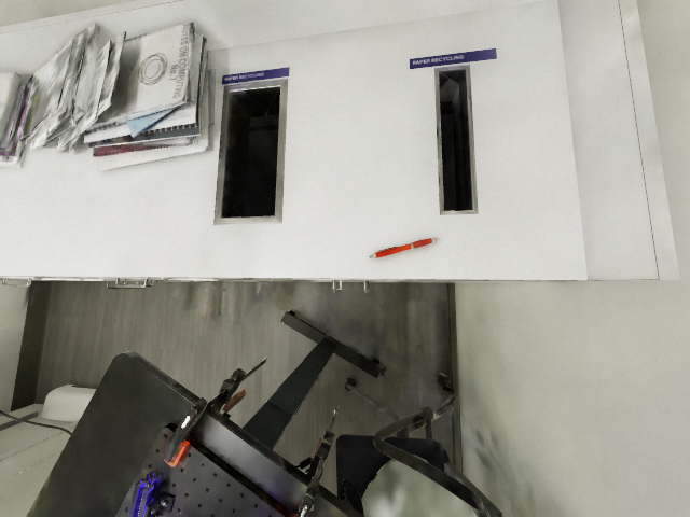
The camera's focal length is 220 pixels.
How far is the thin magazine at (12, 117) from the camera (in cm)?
61.1
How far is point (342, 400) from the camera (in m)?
1.248
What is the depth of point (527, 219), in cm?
42.1
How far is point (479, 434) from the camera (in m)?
0.874
